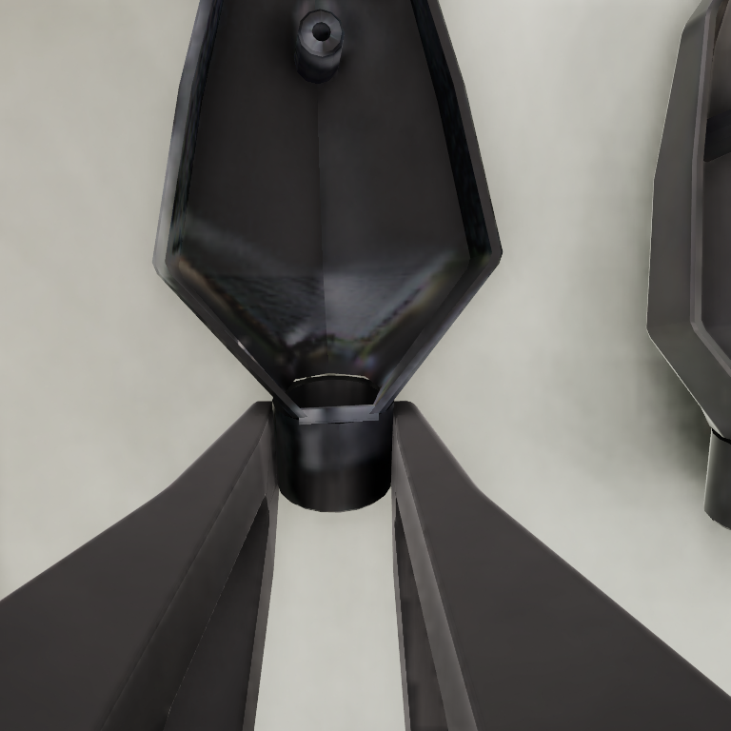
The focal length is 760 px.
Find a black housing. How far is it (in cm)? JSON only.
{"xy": [353, 214], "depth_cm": 11.9}
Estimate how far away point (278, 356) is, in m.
0.115
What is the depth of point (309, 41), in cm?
10.3
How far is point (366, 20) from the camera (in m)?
0.110
